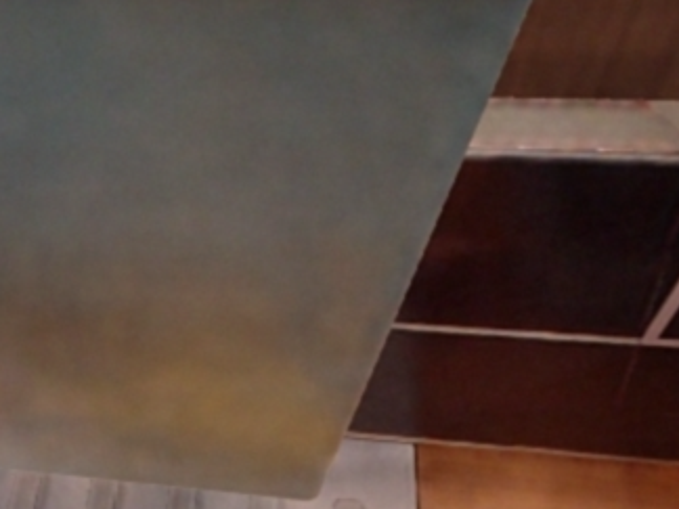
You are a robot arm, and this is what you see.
(1) Tell me: point <575, 371> or point <177, 126>, which is nearer the camera?
Solution: point <177, 126>
(2) What is the depth value of point <571, 128>?
Solution: The camera is 11.6 centimetres from point <571, 128>.
(3) Point <273, 361> is how far from the camera?
Solution: 7.7 centimetres.
